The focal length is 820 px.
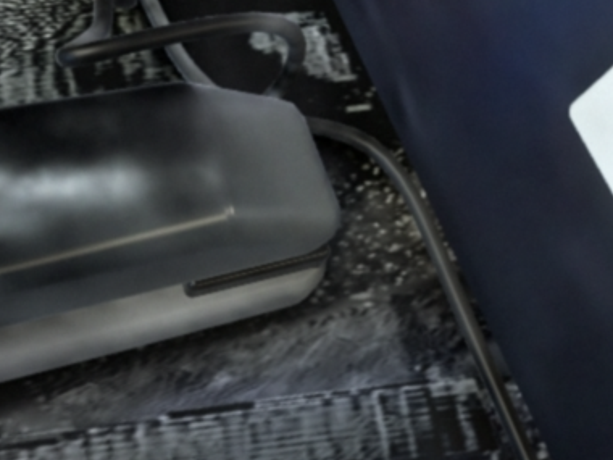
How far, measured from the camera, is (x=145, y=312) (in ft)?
0.671

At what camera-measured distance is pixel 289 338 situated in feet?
0.783

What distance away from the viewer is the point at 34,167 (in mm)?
160

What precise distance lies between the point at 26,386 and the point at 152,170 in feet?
0.268

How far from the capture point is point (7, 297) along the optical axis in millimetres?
159

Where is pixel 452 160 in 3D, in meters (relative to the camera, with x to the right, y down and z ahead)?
(0.043, -0.021, 0.251)

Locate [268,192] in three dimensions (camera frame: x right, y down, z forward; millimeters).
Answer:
(-9, -8, 184)

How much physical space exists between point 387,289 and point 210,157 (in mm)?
96

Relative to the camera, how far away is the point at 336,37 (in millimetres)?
285

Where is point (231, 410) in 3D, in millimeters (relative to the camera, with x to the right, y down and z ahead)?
(-21, 50, 226)

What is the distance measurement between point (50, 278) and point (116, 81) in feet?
0.370

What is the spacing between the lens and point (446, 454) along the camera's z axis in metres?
0.239

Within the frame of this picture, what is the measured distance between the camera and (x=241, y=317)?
225 mm

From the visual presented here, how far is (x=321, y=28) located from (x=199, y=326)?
0.398 feet

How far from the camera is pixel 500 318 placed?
0.251m

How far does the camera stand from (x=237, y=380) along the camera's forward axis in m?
0.230
